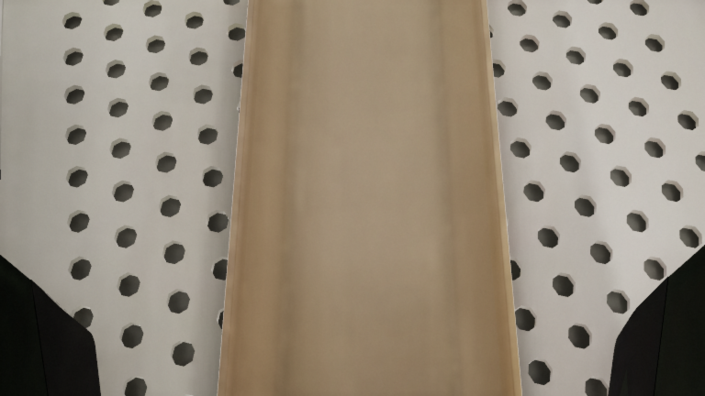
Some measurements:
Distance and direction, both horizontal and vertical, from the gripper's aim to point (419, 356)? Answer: Right by 1.3 centimetres; down by 2.5 centimetres
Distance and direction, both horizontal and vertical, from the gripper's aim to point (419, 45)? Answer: Right by 1.5 centimetres; up by 3.0 centimetres
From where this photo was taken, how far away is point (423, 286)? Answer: Around 15.0 centimetres
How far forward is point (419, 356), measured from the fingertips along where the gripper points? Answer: Around 4.2 centimetres
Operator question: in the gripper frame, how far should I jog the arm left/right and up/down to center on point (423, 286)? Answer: Right by 1.4 centimetres; down by 1.4 centimetres
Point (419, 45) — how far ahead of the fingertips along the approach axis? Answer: Around 8.7 centimetres
